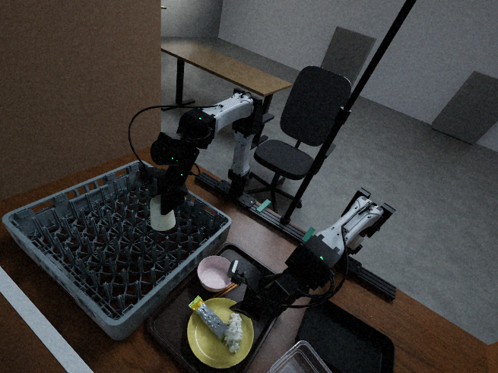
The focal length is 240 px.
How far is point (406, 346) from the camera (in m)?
0.78
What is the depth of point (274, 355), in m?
0.68
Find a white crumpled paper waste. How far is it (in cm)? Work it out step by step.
Position in the image: (232, 334)
Edges: (233, 313), (233, 352)
Span in pixels = 352 - 313 = 39 px
True span ~ 10.4 cm
Distance from the camera = focal length * true span / span in pixels = 240 * 10.4 / 39 = 64.0 cm
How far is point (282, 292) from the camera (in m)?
0.43
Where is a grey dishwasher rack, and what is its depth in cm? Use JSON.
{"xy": [18, 220], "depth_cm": 71.6}
